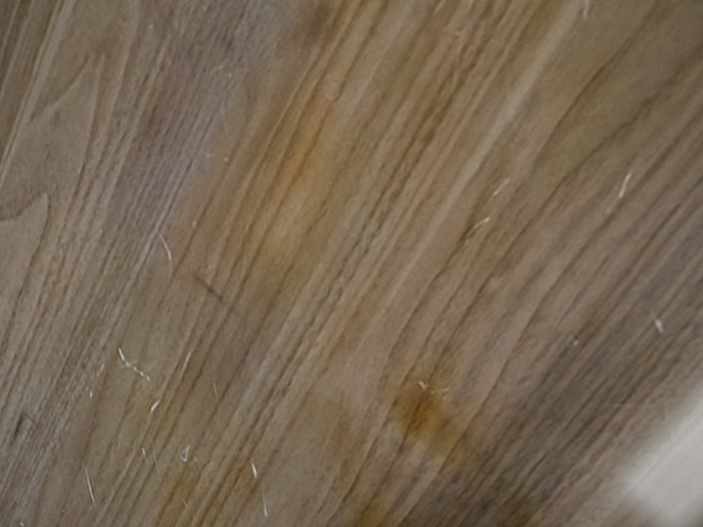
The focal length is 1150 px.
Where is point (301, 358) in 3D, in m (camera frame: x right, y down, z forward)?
(-0.019, 0.037, 0.444)

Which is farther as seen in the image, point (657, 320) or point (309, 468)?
point (309, 468)

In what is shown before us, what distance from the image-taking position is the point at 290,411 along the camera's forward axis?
454 mm

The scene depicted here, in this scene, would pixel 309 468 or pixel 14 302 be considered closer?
pixel 309 468

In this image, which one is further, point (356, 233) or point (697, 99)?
point (356, 233)

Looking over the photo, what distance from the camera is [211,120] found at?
43.6 centimetres

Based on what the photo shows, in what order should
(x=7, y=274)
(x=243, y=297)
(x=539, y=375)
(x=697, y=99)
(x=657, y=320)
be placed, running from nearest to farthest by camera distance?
(x=697, y=99), (x=657, y=320), (x=539, y=375), (x=243, y=297), (x=7, y=274)

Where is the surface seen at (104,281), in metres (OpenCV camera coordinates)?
(-0.104, 0.008, 0.488)

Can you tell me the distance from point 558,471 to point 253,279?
5.39 inches

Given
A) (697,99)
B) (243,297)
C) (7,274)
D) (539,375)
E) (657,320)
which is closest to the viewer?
(697,99)

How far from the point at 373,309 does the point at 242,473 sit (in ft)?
0.340

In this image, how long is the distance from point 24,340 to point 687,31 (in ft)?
1.073

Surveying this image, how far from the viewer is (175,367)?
0.480 metres

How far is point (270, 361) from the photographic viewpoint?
0.453 metres

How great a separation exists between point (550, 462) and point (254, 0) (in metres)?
0.195

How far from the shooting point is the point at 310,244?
16.84 inches

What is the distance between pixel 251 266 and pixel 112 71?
0.313 feet

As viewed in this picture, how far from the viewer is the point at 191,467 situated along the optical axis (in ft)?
1.609

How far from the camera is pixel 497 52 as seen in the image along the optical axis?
369 millimetres

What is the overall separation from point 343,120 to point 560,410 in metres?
0.127

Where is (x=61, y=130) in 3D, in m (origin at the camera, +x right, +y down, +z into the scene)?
(-0.120, -0.055, 0.477)

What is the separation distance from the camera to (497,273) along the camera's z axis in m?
0.391

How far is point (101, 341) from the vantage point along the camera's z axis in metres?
0.498
